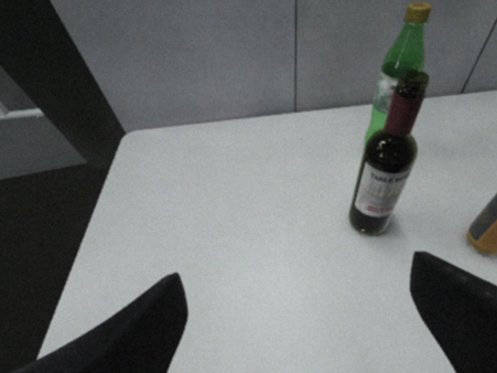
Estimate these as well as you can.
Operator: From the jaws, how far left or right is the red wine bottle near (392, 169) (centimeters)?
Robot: Close to 12.2 centimeters right.
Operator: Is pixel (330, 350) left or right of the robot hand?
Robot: Looks like right.
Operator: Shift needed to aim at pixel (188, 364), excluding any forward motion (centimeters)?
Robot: 11.5 centimeters left and 21.8 centimeters down to line up with pixel (188, 364).
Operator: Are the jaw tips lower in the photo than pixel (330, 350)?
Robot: No.
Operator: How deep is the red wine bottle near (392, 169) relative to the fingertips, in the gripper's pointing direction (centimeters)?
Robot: Still 20.5 centimeters.
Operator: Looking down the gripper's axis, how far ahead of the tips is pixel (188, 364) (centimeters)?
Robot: Approx. 13.9 centimeters.
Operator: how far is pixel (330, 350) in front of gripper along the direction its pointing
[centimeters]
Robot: 14.6 centimeters from the fingertips.
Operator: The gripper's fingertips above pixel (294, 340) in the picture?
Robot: Yes.
